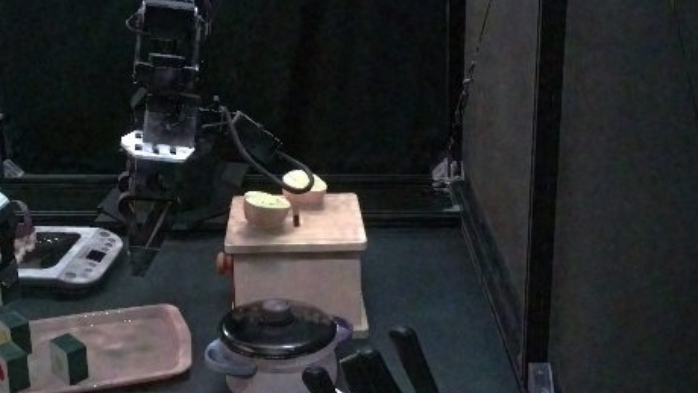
- nearer of the cookware and the white toy appliance at (59,257): the cookware
- longest side of the cookware: 11.2 centimetres
- line length the cookware at (245,322) to the white toy appliance at (59,257): 34.6 centimetres
